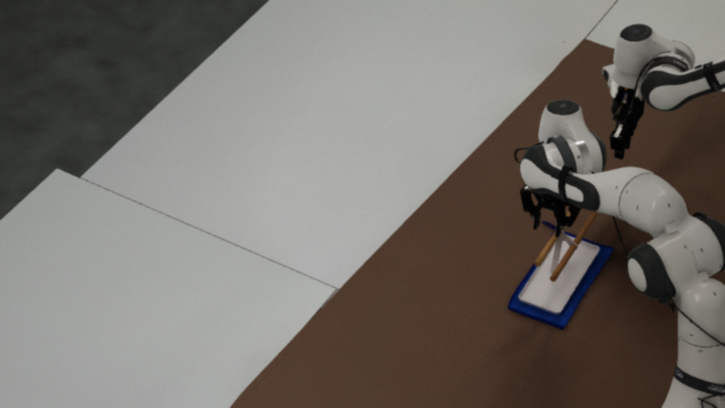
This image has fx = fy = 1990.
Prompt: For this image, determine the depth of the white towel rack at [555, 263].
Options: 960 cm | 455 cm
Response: 455 cm

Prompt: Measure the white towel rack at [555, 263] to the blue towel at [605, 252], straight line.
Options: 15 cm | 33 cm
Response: 15 cm

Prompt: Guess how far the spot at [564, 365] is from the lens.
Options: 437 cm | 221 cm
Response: 437 cm

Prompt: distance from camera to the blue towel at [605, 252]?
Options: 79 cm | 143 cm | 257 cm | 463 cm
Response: 463 cm

